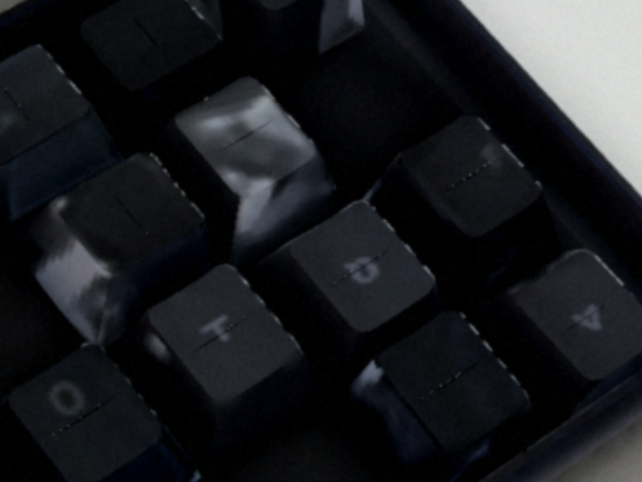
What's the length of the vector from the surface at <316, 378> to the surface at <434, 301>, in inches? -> 0.6
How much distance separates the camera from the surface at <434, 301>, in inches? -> 9.7
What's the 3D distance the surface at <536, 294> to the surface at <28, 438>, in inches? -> 2.4
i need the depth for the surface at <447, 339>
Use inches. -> 9.5
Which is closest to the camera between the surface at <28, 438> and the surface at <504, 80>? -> surface at <28, 438>
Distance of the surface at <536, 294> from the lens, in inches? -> 9.7
